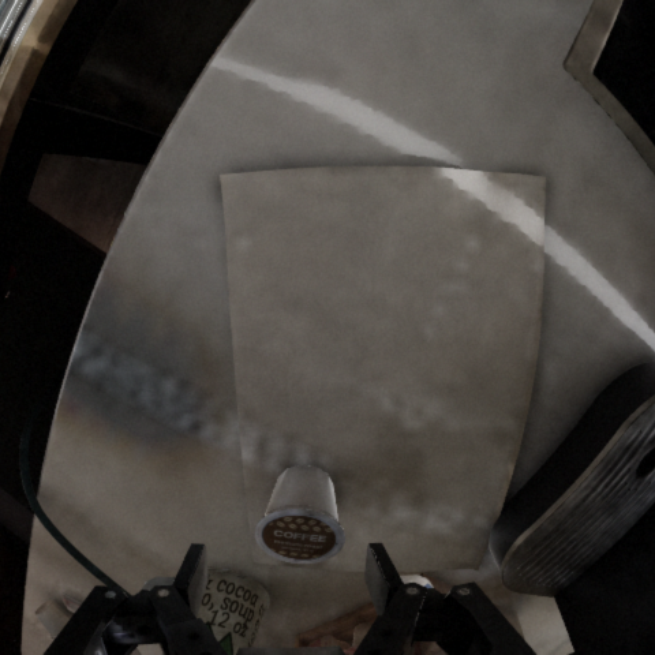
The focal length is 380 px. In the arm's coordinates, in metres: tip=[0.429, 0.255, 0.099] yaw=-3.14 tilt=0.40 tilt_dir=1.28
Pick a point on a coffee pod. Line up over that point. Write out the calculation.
Coffee pod: pixel (288, 515)
Spot straight below the gripper: (290, 521)
Error right in the picture ≈ -0.001 m
Error up in the picture ≈ 0.005 m
Picture right, in the arm's axes = (cos(yaw), sin(yaw)) = (cos(-3.14), sin(-3.14)) = (-1.000, -0.002)
Picture up, in the arm's axes = (-sin(yaw), cos(yaw)) = (0.002, -1.000)
Move = error right × picture right + error up × picture up = -0.001 × (-1.000, -0.002) + 0.005 × (0.002, -1.000) = (0.001, -0.005) m
Goal = tip + move = (0.429, 0.255) + (0.001, -0.005) = (0.430, 0.250) m
Length of the move = √(0.001² + (-0.005)²) = 0.005 m
Already lined up (within 0.02 m)? 0.005 < 0.02, so yes
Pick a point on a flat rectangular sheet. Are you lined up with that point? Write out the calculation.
Flat rectangular sheet: pixel (341, 268)
Spot straight below the gripper: (290, 521)
Error right in the picture ≈ 0.019 m
Error up in the picture ≈ 0.123 m
Picture right, in the arm's axes = (cos(yaw), sin(yaw)) = (cos(-3.14), sin(-3.14)) = (-1.000, -0.002)
Picture up, in the arm's axes = (-sin(yaw), cos(yaw)) = (0.002, -1.000)
Move = error right × picture right + error up × picture up = 0.019 × (-1.000, -0.002) + 0.123 × (0.002, -1.000) = (-0.019, -0.123) m
Goal = tip + move = (0.429, 0.255) + (-0.019, -0.123) = (0.410, 0.132) m
Length of the move = √((-0.019)² + (-0.123)²) = 0.124 m
Lined up (within 0.02 m)? 0.124 ≥ 0.02, so no
